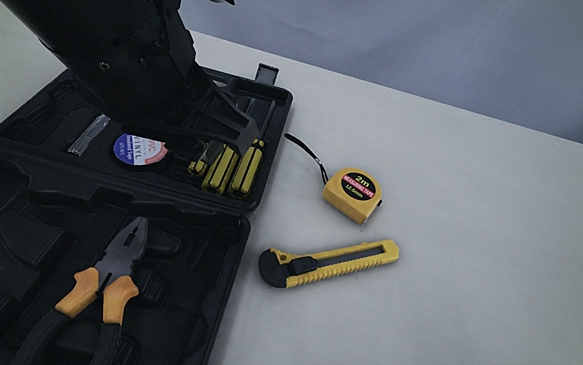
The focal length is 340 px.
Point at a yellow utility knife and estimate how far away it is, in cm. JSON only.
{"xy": [340, 262], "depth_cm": 33.2}
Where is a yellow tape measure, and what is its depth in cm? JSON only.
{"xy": [354, 201], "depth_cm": 36.5}
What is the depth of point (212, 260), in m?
0.30
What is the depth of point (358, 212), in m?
0.36
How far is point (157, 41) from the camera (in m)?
0.18
